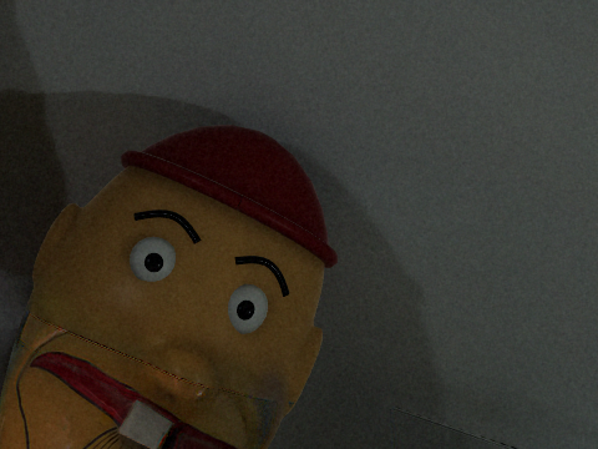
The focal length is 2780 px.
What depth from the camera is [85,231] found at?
5.252 ft

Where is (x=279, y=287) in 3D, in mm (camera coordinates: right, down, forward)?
(-11, 36, 1594)

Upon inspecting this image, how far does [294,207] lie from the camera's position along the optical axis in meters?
1.605

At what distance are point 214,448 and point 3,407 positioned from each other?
136 mm

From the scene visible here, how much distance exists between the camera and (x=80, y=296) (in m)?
1.585

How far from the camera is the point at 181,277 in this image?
1574mm

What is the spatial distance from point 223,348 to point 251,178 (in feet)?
0.328

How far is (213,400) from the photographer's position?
1576 millimetres

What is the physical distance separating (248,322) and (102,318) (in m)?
0.083

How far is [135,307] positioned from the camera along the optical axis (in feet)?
5.161

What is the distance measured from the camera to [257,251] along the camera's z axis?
5.208 ft

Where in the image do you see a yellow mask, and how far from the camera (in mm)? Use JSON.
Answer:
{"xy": [166, 246], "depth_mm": 1574}

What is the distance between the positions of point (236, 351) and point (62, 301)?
0.104m

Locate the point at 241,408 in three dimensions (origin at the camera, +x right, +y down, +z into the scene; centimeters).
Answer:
(-3.3, 10.5, 158.9)

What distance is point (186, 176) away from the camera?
1588 mm
